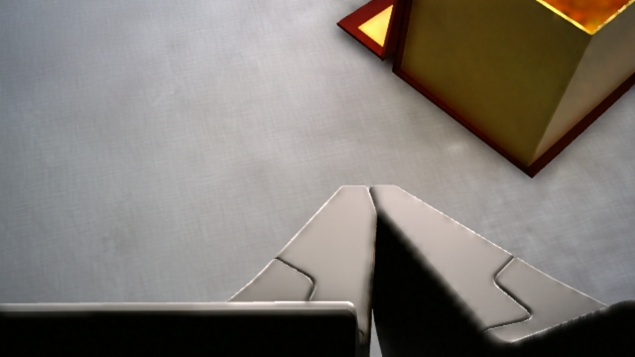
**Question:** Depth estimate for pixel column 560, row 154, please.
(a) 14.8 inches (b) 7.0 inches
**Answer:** a

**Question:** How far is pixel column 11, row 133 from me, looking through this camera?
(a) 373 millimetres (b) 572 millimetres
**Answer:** a

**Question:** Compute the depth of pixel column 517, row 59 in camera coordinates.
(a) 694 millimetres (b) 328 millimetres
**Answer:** b

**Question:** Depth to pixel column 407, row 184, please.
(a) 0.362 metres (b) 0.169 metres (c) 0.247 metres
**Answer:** a

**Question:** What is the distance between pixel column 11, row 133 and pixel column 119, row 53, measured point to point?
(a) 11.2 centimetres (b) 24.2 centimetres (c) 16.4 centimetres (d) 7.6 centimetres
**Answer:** d

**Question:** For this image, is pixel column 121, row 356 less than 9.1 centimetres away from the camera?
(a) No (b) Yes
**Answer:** b

